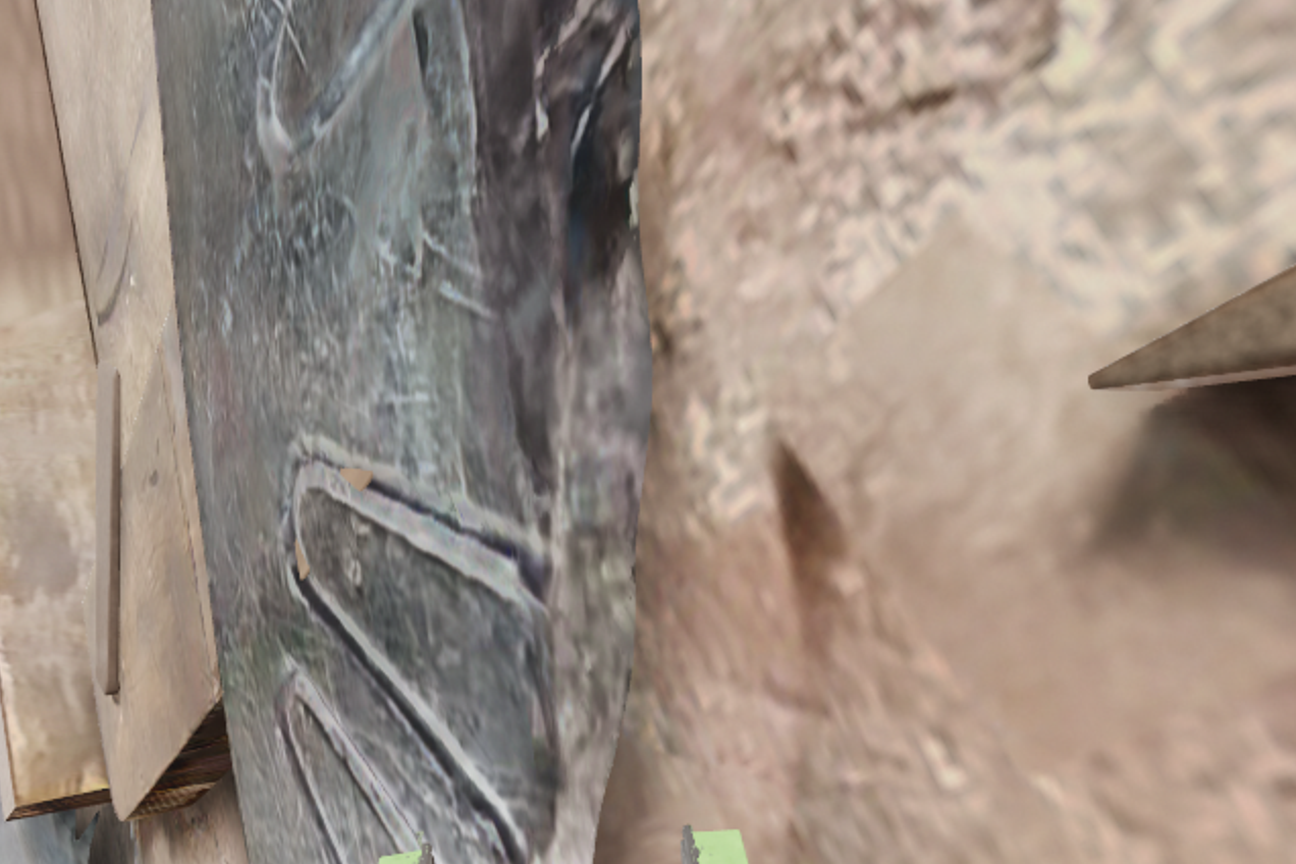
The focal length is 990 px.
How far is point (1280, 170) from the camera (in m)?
0.13
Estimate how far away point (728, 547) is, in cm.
21.1
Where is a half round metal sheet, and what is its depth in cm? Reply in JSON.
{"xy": [498, 302], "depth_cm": 20.5}
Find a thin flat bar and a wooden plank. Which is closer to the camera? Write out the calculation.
Thin flat bar: at (109, 565), depth ~ 50.3 cm
Wooden plank: at (25, 530), depth ~ 61.2 cm
Compare the depths: 50.3 < 61.2
Closer: thin flat bar
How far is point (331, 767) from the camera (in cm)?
30.4
